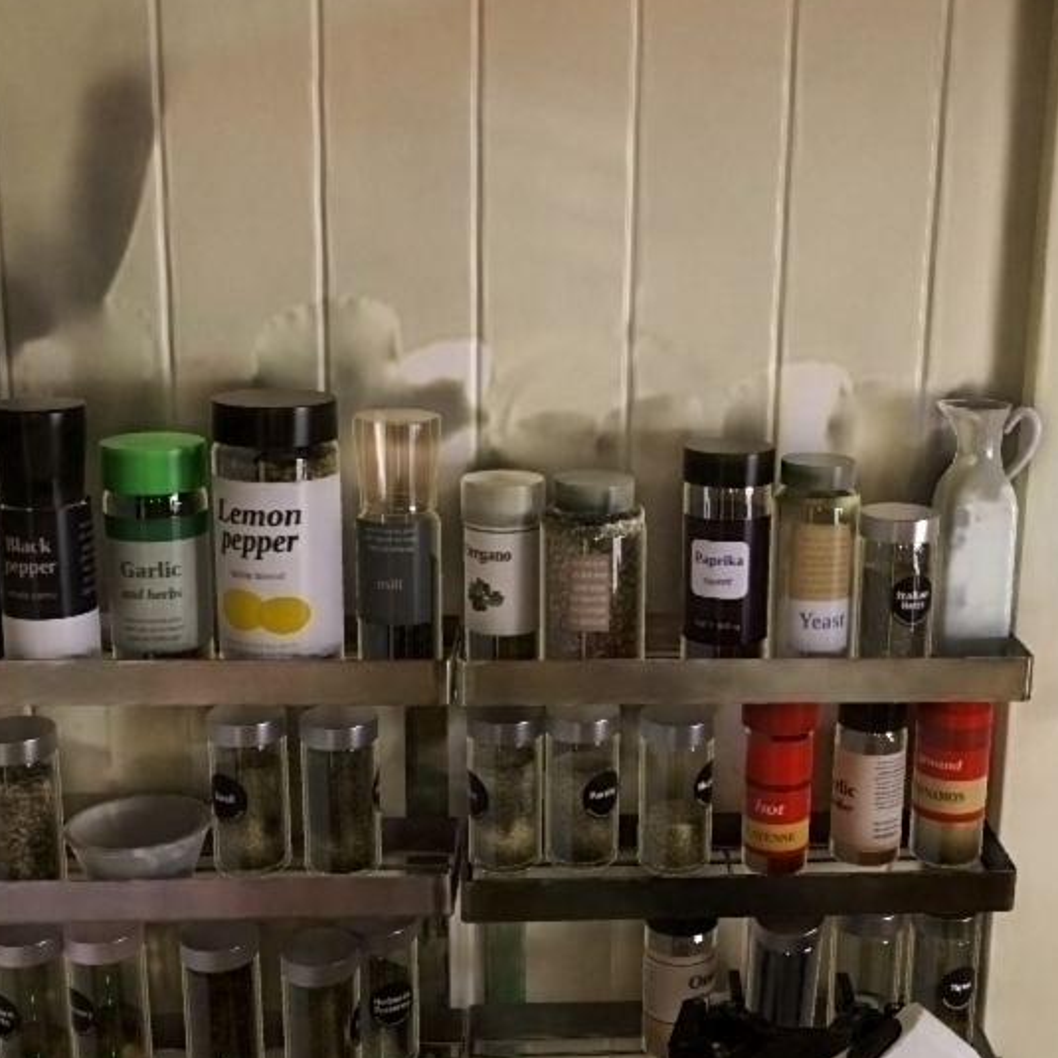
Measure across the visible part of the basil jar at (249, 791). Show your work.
True size ≈ 4.1 cm
Edges: (211, 793), (288, 790)
Size in the image = √((288 - 211)² + (793 - 790)²) = 77 px
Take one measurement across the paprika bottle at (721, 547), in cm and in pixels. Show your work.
True size ≈ 4.7 cm
Edges: (682, 547), (769, 548)
Size in the image = √((769 - 682)² + (548 - 547)²) = 87 px
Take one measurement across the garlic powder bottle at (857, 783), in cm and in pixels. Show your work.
True size ≈ 4.1 cm
Edges: (832, 782), (903, 786)
Size in the image = √((903 - 832)² + (786 - 782)²) = 71 px
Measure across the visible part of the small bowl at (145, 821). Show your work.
True size ≈ 7.3 cm
Edges: (63, 837), (205, 837)
Size in the image = 205 - 63 = 142 px
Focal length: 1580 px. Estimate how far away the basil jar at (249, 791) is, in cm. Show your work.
Distance from the camera = focal length · true size / size in the image = 1580 · 4.1 / 77 = 84.1 cm
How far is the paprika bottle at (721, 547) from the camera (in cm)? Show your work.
Distance from the camera = focal length · true size / size in the image = 1580 · 4.7 / 87 = 85.4 cm
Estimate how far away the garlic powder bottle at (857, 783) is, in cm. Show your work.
Distance from the camera = focal length · true size / size in the image = 1580 · 4.1 / 71 = 91.2 cm
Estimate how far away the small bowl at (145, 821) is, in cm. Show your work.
Distance from the camera = focal length · true size / size in the image = 1580 · 7.3 / 142 = 81.2 cm
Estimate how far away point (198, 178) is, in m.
0.838
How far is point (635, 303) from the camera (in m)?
0.875
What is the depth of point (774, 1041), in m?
0.767
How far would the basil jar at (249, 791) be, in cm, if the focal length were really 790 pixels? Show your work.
Distance from the camera = focal length · true size / size in the image = 790 · 4.1 / 77 = 42.1 cm
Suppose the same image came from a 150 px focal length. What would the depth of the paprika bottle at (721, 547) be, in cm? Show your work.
Distance from the camera = focal length · true size / size in the image = 150 · 4.7 / 87 = 8.1 cm
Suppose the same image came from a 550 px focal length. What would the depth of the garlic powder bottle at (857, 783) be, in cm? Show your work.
Distance from the camera = focal length · true size / size in the image = 550 · 4.1 / 71 = 31.8 cm
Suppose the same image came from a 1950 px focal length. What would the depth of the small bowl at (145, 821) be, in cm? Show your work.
Distance from the camera = focal length · true size / size in the image = 1950 · 7.3 / 142 = 100.2 cm
